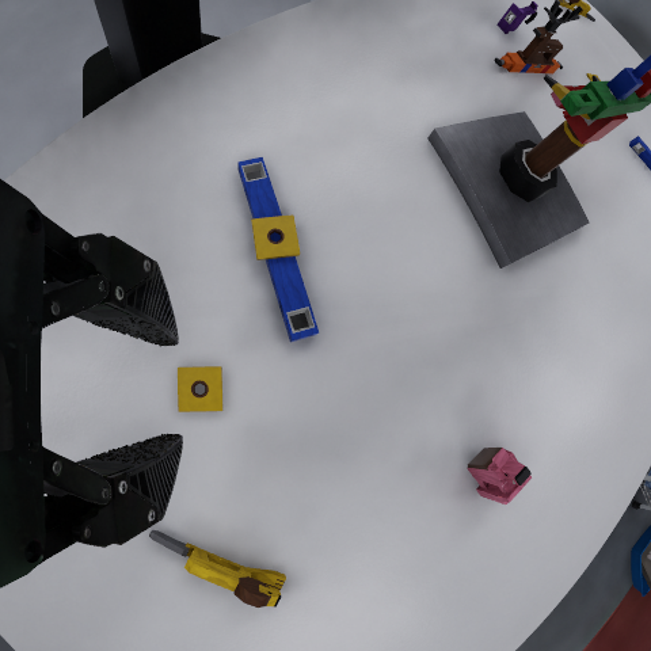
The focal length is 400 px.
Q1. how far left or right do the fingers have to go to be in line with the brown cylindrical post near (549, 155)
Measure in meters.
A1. right by 0.252

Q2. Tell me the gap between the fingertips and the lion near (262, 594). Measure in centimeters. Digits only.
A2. 13.2

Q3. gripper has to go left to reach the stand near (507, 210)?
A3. no

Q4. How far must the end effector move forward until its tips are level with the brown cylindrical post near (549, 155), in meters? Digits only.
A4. 0.049

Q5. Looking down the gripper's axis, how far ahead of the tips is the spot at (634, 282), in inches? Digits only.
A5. 6.1

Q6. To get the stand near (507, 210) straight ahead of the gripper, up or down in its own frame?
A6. up

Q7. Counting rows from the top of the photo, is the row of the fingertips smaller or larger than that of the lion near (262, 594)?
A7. smaller

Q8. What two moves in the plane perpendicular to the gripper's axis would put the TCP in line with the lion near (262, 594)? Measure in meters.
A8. right by 0.042 / down by 0.123

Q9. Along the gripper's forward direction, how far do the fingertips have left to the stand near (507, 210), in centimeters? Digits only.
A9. 9.1

